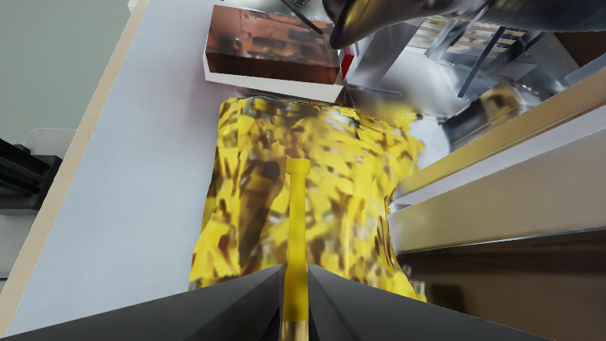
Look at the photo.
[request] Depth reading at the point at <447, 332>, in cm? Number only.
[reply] 2.0
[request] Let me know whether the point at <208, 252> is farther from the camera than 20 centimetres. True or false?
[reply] false
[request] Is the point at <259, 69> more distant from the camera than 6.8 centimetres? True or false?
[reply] true
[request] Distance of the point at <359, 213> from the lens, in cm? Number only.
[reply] 13.3
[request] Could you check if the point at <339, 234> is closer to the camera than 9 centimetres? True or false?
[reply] false
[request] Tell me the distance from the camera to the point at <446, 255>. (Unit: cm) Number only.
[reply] 12.3
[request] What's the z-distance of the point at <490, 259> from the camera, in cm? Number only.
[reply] 10.7
